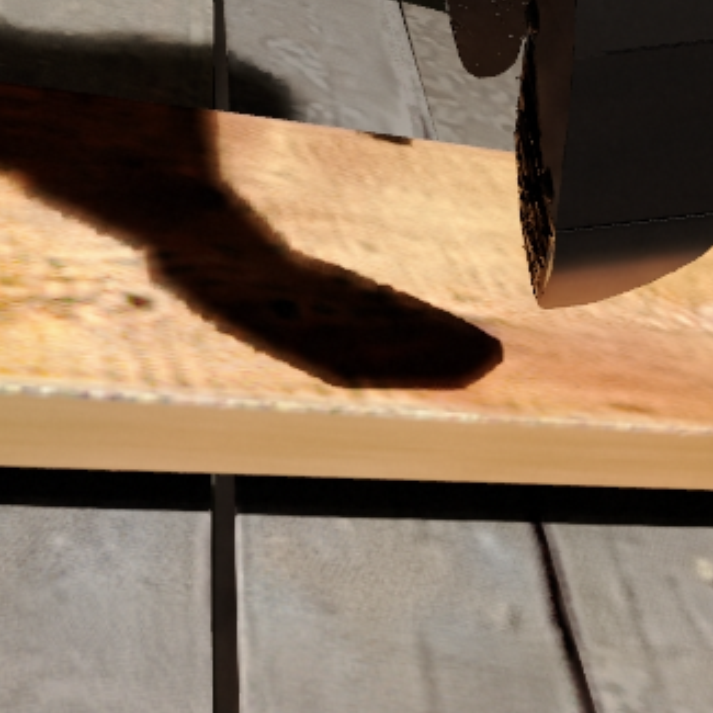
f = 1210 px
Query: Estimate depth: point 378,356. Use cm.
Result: approx. 24.0 cm
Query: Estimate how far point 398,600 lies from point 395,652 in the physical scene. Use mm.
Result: approx. 13 mm
